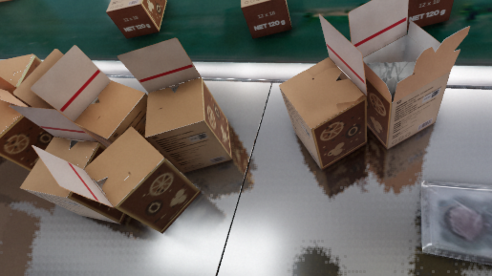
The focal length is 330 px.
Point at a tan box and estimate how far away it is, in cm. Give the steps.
Pixel: (199, 118)
Endpoints: (146, 117), (211, 94)
Size in pixels = sqrt((211 - 146)^2 + (117 - 94)^2) = 69 px
Real size: about 8.6 cm
Distance from the camera = focal length * real size / size in pixels = 330 * 8.6 / 69 = 41.1 cm
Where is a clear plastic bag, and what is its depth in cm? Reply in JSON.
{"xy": [455, 210], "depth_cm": 35.7}
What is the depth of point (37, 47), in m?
0.75
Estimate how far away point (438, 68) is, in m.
0.32
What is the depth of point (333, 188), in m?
0.41
